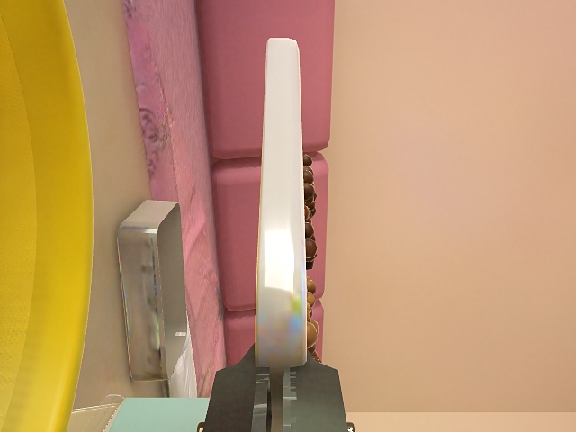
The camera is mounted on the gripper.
(1) Does the grey rectangular container located at 140,274 or the point at 78,243 sit farther from the camera? Return JSON.
Solution: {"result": "grey rectangular container located at 140,274"}
(2) How far back from the lens is the point at 285,202? (Unit: centimeters) Return JSON.
Solution: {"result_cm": 14.6}
(3) Say the depth of the point at 282,309. (Unit: centimeters) Return JSON.
Solution: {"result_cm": 12.6}
(4) distance from camera to the point at 149,372? (Unit: centimeters) Return JSON.
Solution: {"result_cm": 67.2}
(5) Please report the distance between the lens and the point at 3,48. (Unit: centimeters) Return JSON.
Solution: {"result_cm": 22.6}
